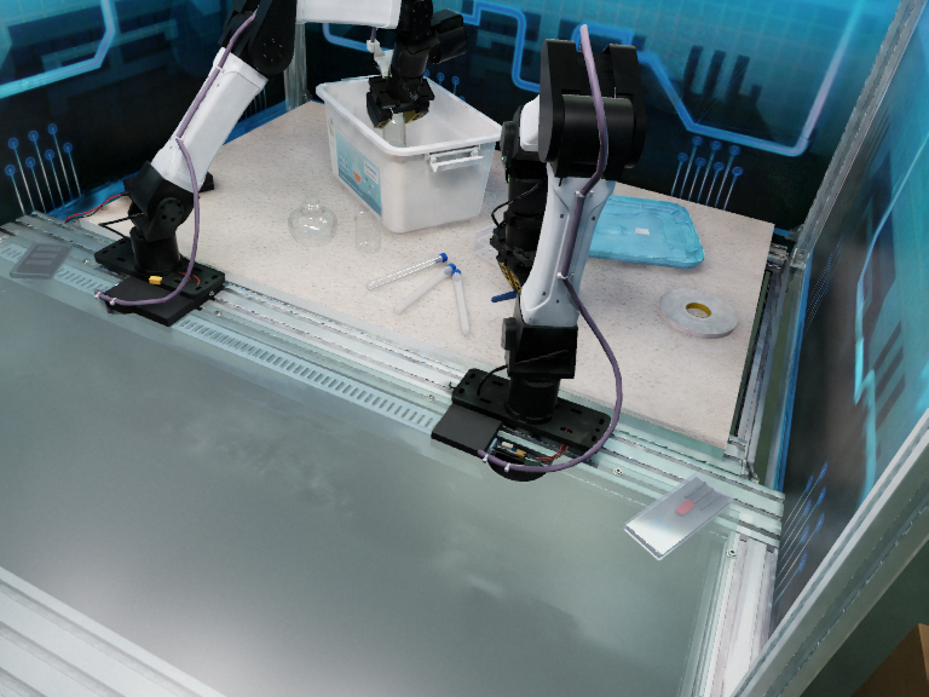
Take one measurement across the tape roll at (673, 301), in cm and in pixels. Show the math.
Real size ~ 12.6 cm
Opposite edges: (659, 300), (736, 326)
Size in the image = sqrt((736 - 659)**2 + (326 - 300)**2) = 81 px
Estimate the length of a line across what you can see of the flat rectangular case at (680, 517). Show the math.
Real size ~ 5.7 cm
Opposite edges: (663, 495), (694, 534)
Size in the image = sqrt((694 - 663)**2 + (534 - 495)**2) = 50 px
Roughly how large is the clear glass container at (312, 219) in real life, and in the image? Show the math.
Real size ~ 7.7 cm
Opposite edges: (291, 235), (327, 208)
Size in the image = sqrt((327 - 291)**2 + (235 - 208)**2) = 45 px
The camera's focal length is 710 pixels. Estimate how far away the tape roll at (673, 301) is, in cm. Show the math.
Depth = focal length * real size / size in the image = 710 * 12.6 / 81 = 110.4 cm
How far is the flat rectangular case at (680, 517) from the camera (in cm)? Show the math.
Depth = focal length * real size / size in the image = 710 * 5.7 / 50 = 80.9 cm
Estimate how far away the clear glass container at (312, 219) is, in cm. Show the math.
Depth = focal length * real size / size in the image = 710 * 7.7 / 45 = 121.5 cm
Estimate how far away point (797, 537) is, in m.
0.74
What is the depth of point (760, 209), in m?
1.45
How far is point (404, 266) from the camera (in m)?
1.19
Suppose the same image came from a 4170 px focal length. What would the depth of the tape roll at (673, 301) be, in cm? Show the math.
Depth = focal length * real size / size in the image = 4170 * 12.6 / 81 = 648.7 cm
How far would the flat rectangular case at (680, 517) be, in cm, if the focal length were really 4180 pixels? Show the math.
Depth = focal length * real size / size in the image = 4180 * 5.7 / 50 = 476.5 cm
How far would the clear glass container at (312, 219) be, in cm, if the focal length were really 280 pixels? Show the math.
Depth = focal length * real size / size in the image = 280 * 7.7 / 45 = 47.9 cm
